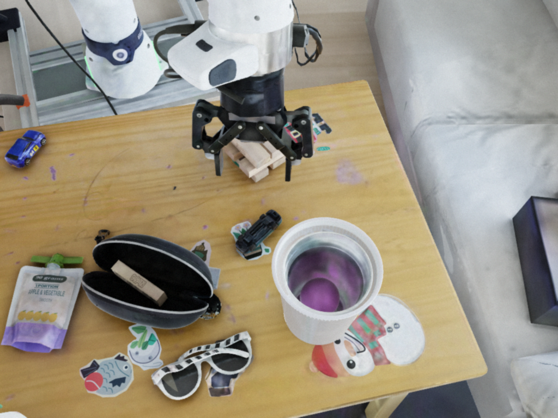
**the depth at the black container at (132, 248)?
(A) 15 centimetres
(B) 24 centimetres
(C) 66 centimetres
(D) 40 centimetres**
C

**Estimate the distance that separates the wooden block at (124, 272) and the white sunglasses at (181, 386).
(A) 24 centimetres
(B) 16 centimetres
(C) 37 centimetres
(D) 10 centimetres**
B

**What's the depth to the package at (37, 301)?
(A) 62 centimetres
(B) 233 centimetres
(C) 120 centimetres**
A

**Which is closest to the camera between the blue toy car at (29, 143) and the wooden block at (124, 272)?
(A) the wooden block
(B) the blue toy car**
A

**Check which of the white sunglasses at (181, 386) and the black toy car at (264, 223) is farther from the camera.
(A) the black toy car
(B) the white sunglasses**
A

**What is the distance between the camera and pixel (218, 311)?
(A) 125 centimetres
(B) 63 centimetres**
B

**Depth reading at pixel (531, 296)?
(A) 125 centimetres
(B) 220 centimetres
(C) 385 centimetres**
A

